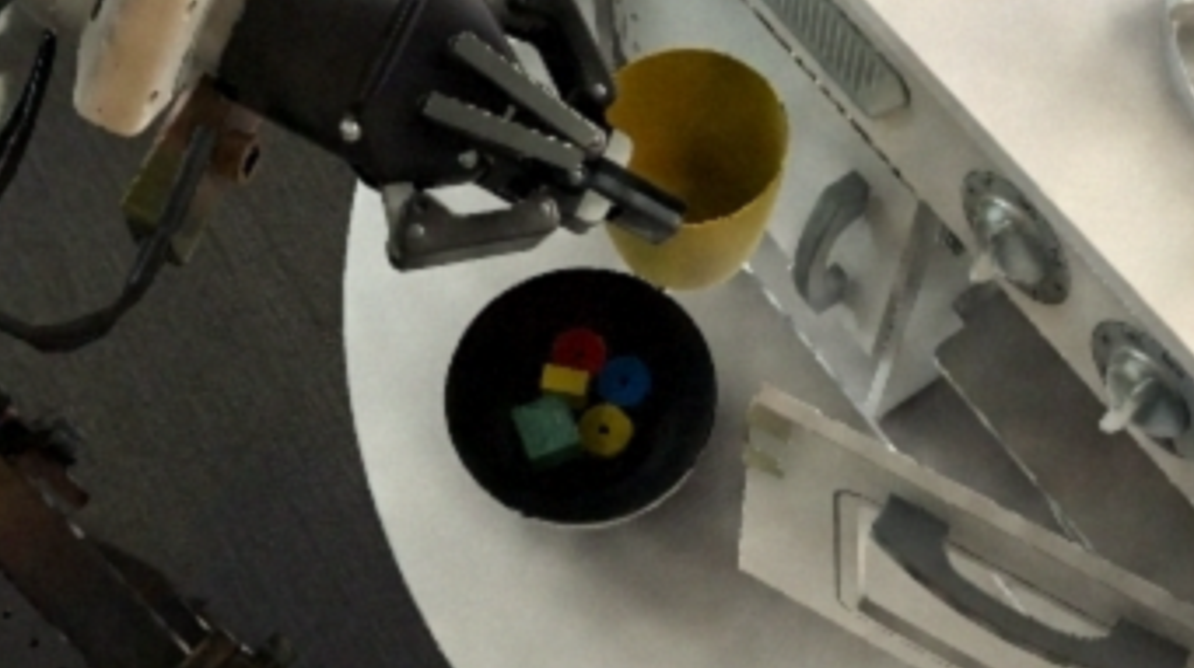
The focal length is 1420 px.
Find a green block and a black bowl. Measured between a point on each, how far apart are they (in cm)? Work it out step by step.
Green block: pixel (544, 435), depth ≈ 91.5 cm
Black bowl: pixel (488, 351), depth ≈ 94.2 cm
Difference across the image ≈ 6.6 cm
Depth difference = 94.2 − 91.5 = 2.7 cm
Total distance = √(difference across the image² + depth difference²) = √(6.6² + 2.7²) = 7.1 cm
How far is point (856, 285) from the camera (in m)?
0.717
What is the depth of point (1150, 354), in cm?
49.5
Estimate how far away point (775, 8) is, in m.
0.607
